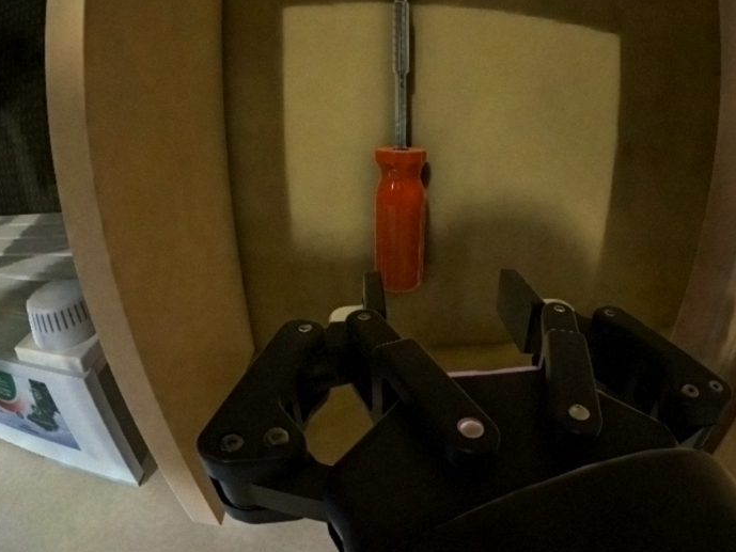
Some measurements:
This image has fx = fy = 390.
How far would I have to move to get from the spot at (159, 409) to the orange screwdriver seen at (407, 206) in a straight line (centimeters)? Round it.
Answer: around 16 cm
In terms of depth, which comes first from the camera: the spot at (159, 409) or the spot at (434, 160)?
Answer: the spot at (159, 409)
Tell me whether the spot at (480, 242) is closer to the camera than the spot at (291, 92).
Answer: no
Estimate how far from the lens the orange screwdriver seen at (407, 206) is. (Unit: centimeters) Round it.
Answer: around 21 cm
Depth reading at the spot at (322, 141) (centimeters)? Round it.
Answer: around 22 cm
Find the depth of the spot at (572, 164). (Unit: centimeters) Round it.
Answer: around 23 cm
Please give distance of the spot at (58, 335) from the spot at (291, 92). (Unit: centimeters) Round it.
Answer: around 23 cm
